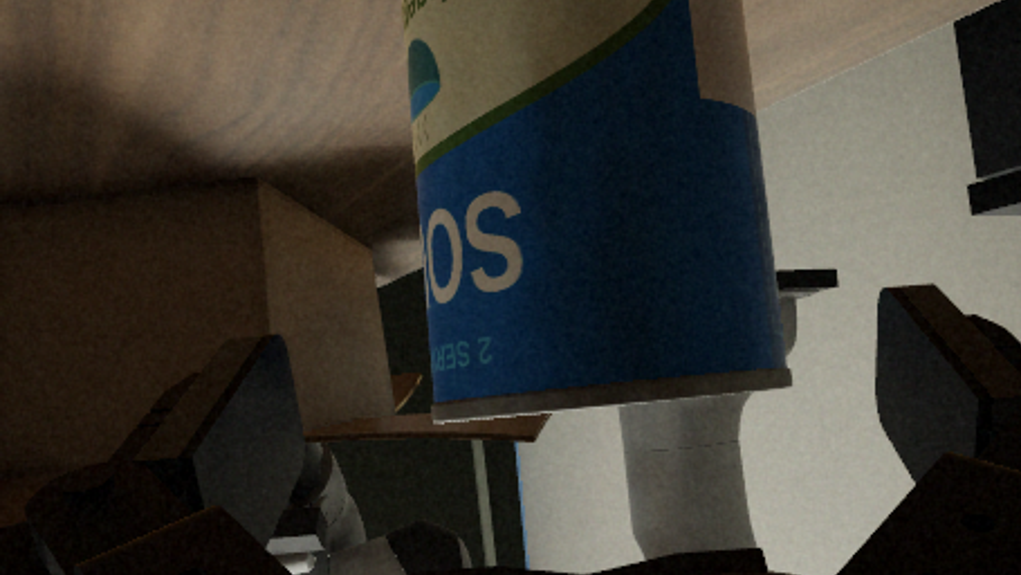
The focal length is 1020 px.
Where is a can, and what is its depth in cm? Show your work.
Pixel: (638, 147)
Edges: (417, 191), (762, 165)
Apparent size = √((762 − 417)² + (191 − 165)²) = 346 px
Real size ≈ 6.0 cm
Depth = focal length × real size / apparent size = 1020 × 6.0 / 346 = 17.7 cm
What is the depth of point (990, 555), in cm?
7.5
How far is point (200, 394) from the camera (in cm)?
12.6
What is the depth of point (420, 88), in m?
0.180
